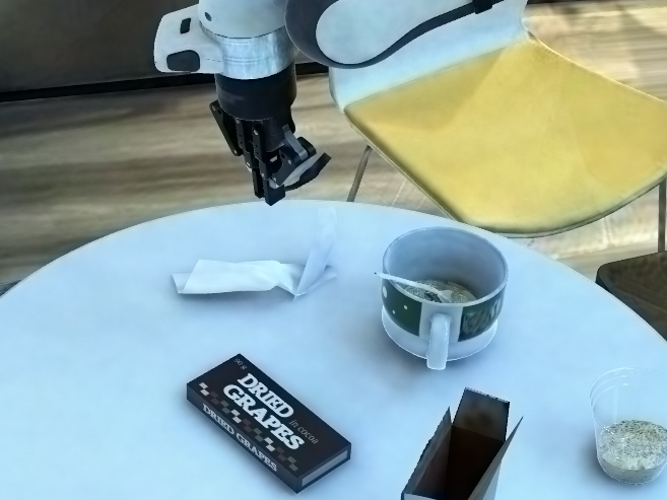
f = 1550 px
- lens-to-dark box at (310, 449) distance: 137 centimetres
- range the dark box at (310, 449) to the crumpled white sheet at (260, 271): 25 centimetres
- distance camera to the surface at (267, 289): 154 centimetres
